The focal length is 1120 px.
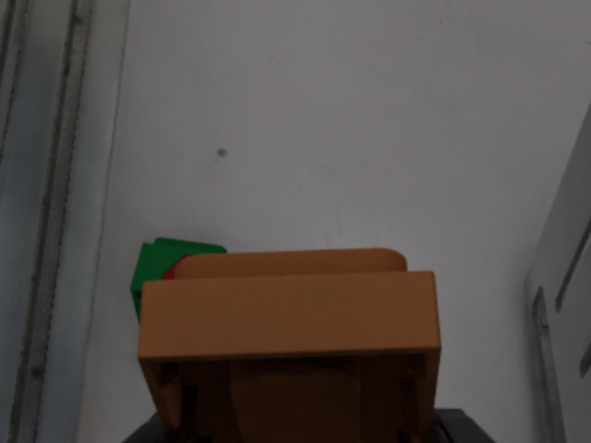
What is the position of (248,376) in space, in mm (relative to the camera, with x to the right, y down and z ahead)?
(-5, 17, 125)

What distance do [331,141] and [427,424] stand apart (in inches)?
13.18

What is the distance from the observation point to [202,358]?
0.383 ft

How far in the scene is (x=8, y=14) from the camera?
536 mm

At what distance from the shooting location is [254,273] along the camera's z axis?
124 millimetres

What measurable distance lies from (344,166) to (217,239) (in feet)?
0.20

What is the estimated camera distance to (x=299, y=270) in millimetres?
124

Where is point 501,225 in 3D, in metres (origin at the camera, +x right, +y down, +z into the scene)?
(0.080, 0.002, 0.438)

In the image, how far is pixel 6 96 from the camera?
510 millimetres

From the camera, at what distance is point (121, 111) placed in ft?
1.54

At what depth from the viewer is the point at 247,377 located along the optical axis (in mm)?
125

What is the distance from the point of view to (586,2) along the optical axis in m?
0.51

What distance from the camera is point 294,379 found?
125mm

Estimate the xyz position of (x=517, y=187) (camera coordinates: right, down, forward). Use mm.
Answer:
(89, -14, 449)
